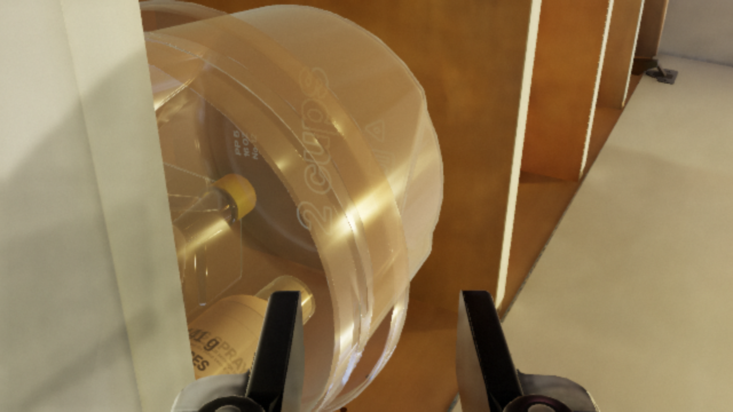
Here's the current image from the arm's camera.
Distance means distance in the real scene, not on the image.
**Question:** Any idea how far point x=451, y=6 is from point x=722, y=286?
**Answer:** Around 0.307 m.

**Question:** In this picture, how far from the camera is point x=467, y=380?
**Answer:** It's roughly 0.135 m from the lens.

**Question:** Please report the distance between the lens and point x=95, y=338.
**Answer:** Point x=95, y=338 sits about 0.139 m away.

